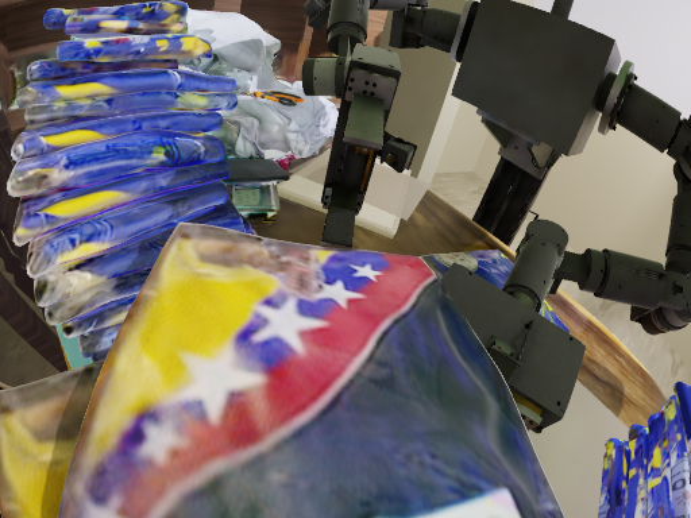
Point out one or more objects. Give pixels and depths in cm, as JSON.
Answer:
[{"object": "blue pack", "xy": [180, 14], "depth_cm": 23.8}, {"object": "folded blue fabric", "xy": [676, 451], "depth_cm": 18.1}]

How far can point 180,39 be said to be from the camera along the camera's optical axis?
0.230 metres

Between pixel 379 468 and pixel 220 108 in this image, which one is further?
pixel 220 108

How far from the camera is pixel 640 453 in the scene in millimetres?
234

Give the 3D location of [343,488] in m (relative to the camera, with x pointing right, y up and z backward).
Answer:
(-0.001, -0.071, -0.089)

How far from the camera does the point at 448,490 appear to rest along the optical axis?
0.093 meters

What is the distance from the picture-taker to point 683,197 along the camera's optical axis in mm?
383

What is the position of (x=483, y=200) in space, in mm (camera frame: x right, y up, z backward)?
(410, 174, -948)

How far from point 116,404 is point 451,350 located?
145 millimetres

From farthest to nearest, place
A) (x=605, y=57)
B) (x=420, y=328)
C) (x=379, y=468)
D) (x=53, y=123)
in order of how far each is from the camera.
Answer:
(x=605, y=57) → (x=53, y=123) → (x=420, y=328) → (x=379, y=468)

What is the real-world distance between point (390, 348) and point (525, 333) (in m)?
0.188

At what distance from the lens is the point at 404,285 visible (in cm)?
19.0

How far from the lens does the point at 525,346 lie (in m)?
0.259

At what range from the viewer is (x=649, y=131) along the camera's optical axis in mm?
411

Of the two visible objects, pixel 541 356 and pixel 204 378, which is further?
pixel 541 356

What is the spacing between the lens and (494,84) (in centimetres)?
58.1

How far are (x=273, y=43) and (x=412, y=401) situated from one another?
94.7 centimetres

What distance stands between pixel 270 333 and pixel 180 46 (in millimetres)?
260
